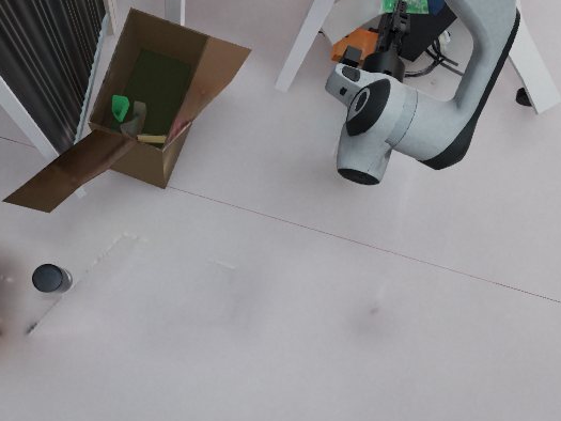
Does point column 216, row 66 sit beyond the 0.7 meters mark from the camera? Yes or no?
yes

The carton located at column 170, row 36: more than 2 meters from the lens or not? Yes or no?
no

Find the real distance, not the image one, between the carton located at column 170, row 36 and point column 400, row 69. In m, please. Reply in plain English.
Taking depth into account, the carton located at column 170, row 36 and point column 400, row 69 are 0.61 meters apart.

Which sits further from the lens, point column 438, row 2 or point column 406, row 47? Reply in plain English.
Measured from the camera, the farther of point column 406, row 47 and point column 438, row 2 is point column 406, row 47.

